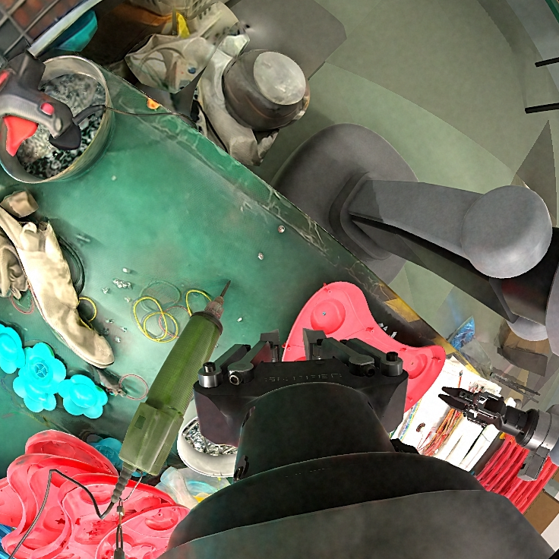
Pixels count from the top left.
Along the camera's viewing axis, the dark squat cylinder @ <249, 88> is fifty-three centimetres out.
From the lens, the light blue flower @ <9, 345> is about twenty-eight centimetres away.
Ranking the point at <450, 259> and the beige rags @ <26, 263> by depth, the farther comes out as the point at <450, 259>.
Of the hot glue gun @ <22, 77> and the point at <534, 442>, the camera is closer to the hot glue gun @ <22, 77>.
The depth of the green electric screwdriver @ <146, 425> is twenty-one centimetres.
